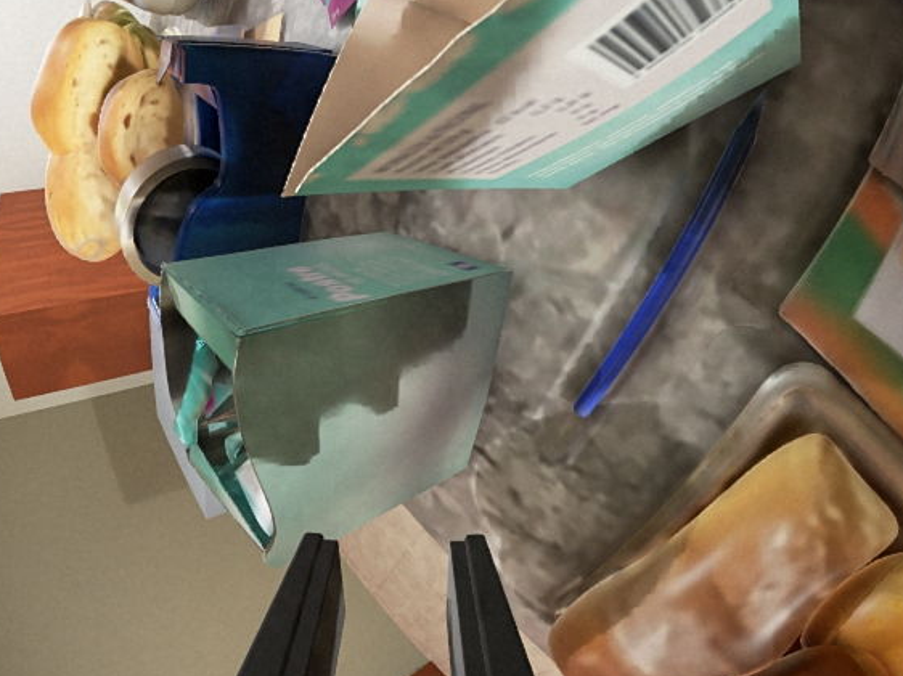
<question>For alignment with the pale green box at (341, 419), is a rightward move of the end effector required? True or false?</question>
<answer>False</answer>
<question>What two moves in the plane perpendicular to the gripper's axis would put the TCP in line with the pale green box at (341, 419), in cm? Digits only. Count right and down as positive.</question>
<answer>-1.9, -1.2</answer>
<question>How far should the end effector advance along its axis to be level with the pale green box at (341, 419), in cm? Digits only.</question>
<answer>6.0</answer>
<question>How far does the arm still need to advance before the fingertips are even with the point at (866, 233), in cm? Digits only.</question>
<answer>1.2</answer>
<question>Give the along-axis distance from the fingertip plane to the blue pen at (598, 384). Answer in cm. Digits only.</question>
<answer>8.6</answer>
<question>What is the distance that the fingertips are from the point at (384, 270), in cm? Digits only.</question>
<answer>12.1</answer>
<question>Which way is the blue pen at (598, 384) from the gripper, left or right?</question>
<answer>right</answer>
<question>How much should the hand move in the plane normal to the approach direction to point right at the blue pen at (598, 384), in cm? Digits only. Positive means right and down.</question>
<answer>7.6, -1.4</answer>
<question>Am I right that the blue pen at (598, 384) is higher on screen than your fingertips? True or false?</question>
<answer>True</answer>
